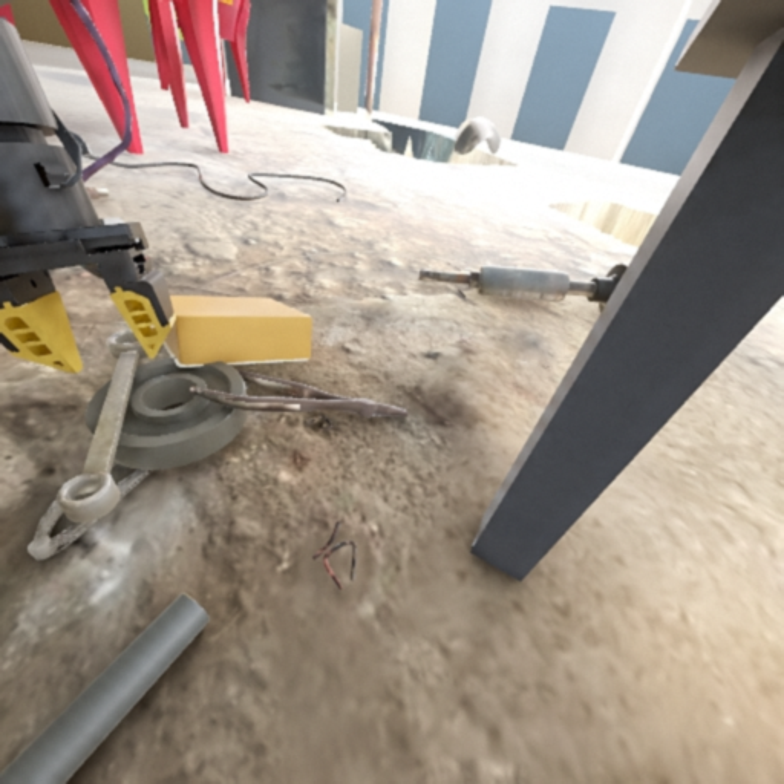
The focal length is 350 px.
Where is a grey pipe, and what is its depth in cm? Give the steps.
Pixel: (75, 741)
Edges: (90, 684), (123, 718)
Size in pixels = √((123 - 90)² + (718 - 684)²) = 47 px
True size ≈ 2.4 cm
Distance from the camera = focal length · true size / size in pixels = 350 · 2.4 / 47 = 17.9 cm
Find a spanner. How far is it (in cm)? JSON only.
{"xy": [94, 493], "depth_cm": 22.2}
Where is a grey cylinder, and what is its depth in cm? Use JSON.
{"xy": [544, 288], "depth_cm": 64.0}
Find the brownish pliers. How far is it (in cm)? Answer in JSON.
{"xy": [250, 377], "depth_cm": 37.8}
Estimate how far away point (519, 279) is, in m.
0.638
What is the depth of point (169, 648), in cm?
19.6
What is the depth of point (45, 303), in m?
0.252
